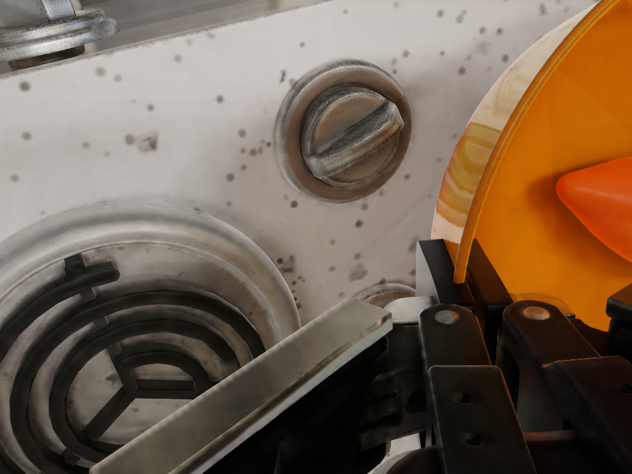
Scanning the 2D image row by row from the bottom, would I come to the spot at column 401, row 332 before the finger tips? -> Yes.
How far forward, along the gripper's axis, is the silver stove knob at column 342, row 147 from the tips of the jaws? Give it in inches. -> 2.6 in more.
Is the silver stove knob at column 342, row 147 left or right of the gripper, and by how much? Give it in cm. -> Something like 2.4 cm to the left.
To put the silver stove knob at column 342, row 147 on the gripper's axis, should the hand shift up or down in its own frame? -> You'd move up.
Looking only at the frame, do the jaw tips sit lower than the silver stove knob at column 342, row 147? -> Yes.
